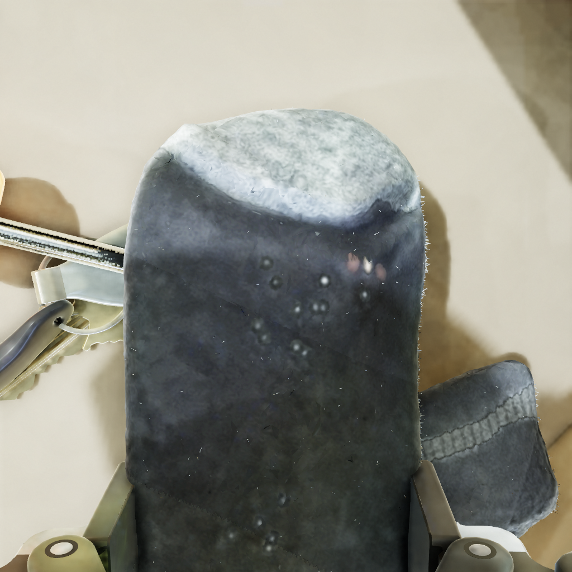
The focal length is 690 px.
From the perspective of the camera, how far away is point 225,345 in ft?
0.499

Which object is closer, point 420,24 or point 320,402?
point 320,402

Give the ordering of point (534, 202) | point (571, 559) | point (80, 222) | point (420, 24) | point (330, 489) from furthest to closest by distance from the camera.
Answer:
point (534, 202) → point (420, 24) → point (80, 222) → point (330, 489) → point (571, 559)

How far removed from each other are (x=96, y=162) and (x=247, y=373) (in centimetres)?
8.0

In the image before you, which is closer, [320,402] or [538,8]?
[320,402]

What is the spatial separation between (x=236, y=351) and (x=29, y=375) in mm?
75

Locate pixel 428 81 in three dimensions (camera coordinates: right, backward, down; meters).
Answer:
(0.046, -0.222, -0.066)

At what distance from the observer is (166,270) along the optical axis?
0.152 metres

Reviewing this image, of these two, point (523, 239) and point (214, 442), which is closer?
point (214, 442)

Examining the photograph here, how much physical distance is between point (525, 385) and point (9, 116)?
16.6 cm

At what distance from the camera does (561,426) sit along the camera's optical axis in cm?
26.8

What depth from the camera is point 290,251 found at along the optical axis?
0.150 metres

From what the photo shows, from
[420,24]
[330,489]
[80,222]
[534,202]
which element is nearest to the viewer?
[330,489]

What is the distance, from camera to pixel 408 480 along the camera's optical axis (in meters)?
0.159

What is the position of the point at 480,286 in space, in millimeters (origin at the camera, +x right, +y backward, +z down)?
(69, -243, 0)

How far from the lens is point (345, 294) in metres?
0.153

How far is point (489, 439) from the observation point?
0.200 m

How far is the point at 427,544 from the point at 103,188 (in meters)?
0.126

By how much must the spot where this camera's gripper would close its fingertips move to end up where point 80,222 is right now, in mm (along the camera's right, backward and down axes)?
(-55, -15, -70)

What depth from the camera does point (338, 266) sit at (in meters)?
0.150

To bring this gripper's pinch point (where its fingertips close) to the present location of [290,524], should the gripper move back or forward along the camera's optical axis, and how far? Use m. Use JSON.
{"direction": "back", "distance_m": 0.024}

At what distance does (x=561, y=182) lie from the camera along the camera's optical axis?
24.7 centimetres

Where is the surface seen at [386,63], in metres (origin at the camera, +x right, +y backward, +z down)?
(0.032, -0.216, -0.070)

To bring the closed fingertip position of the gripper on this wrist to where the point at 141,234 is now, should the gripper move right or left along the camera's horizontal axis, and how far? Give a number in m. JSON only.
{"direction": "left", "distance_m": 0.030}

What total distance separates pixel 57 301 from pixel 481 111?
14.9 centimetres

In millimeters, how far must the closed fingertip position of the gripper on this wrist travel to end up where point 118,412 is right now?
58

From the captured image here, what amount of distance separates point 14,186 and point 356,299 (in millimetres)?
100
